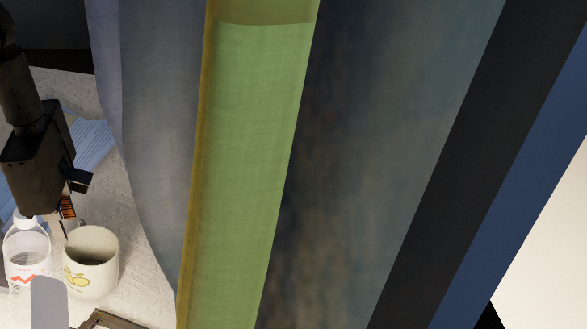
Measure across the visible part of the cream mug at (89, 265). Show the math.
Actual span ~ 11.8 cm
Edge pixels: (88, 299), (92, 225)
Span in pixels = sqrt((92 - 88)**2 + (299 - 225)**2) = 74 px
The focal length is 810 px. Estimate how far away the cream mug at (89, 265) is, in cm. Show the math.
Distance from the camera = focal length * actual span / span in pixels = 810 * 11.8 / 74 = 129.2 cm
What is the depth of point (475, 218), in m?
0.527
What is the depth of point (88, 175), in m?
1.046
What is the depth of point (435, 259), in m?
0.583
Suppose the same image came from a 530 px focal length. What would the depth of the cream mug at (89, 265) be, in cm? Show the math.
Distance from the camera = focal length * actual span / span in pixels = 530 * 11.8 / 74 = 84.5 cm
